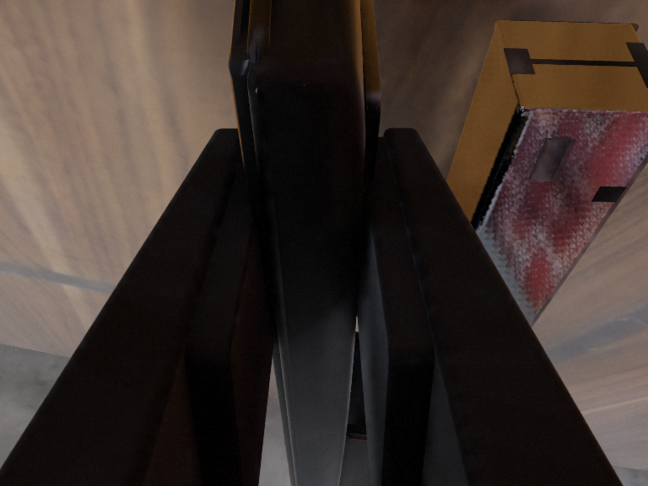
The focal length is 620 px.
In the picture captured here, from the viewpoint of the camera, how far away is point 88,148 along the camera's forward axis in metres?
0.207

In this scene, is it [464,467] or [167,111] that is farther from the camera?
[167,111]

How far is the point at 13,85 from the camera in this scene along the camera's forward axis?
0.181 meters

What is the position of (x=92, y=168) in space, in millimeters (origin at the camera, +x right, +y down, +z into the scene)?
(-82, -26, 220)

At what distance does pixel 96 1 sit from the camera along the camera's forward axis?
5.71 inches

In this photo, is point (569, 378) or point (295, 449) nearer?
point (295, 449)

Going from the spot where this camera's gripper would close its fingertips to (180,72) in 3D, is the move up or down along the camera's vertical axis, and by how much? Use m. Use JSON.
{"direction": "up", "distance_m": 0.041}

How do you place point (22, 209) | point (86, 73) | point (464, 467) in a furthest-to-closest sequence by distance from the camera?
1. point (22, 209)
2. point (86, 73)
3. point (464, 467)

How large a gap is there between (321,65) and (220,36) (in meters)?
0.115

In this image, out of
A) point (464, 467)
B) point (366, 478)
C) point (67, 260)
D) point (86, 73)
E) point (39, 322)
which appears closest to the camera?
point (464, 467)

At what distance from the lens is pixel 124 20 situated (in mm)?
149

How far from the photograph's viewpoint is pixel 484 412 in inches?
1.36

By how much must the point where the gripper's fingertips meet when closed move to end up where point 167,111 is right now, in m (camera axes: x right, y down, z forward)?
(-0.045, -0.035, 0.100)

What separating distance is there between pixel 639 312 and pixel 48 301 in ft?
1.085

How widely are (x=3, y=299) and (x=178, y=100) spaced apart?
0.289 m

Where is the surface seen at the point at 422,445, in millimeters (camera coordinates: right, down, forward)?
(7, 15, 45)

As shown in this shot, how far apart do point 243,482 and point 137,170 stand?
0.605 ft

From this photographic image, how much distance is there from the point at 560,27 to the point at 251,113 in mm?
40

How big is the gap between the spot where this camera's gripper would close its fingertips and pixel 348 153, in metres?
0.032

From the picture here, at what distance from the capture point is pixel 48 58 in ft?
0.549

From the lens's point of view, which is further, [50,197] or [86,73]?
[50,197]

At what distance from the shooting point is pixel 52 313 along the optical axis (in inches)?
16.25

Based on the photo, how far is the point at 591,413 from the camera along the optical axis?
1.403 feet

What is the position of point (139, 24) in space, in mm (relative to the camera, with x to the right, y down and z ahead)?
(-45, -53, 150)

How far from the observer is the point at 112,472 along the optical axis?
0.031m

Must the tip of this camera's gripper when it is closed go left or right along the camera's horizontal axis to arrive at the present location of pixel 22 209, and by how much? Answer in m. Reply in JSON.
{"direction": "left", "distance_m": 0.127}

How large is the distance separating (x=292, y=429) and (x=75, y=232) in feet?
0.696
